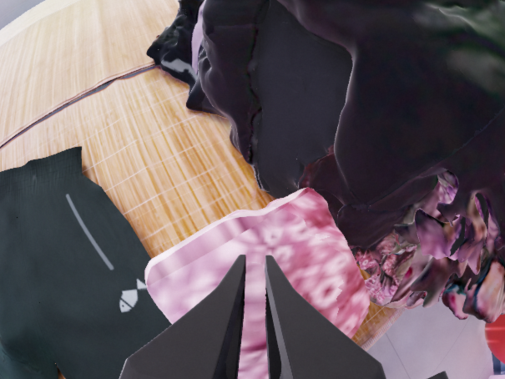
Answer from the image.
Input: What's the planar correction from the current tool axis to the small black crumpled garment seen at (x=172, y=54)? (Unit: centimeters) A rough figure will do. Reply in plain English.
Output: Move the gripper 17 cm to the left and 15 cm up.
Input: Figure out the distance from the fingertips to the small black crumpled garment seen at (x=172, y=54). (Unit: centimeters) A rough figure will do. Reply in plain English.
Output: Roughly 43 cm.
